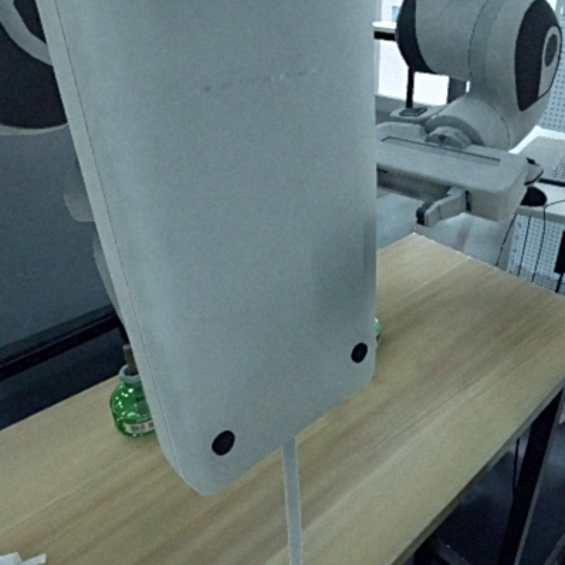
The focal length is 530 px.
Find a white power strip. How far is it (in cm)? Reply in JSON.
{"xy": [257, 30], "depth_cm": 13.1}
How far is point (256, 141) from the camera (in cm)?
14.2
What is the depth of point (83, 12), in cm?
10.3
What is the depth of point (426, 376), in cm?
50.2
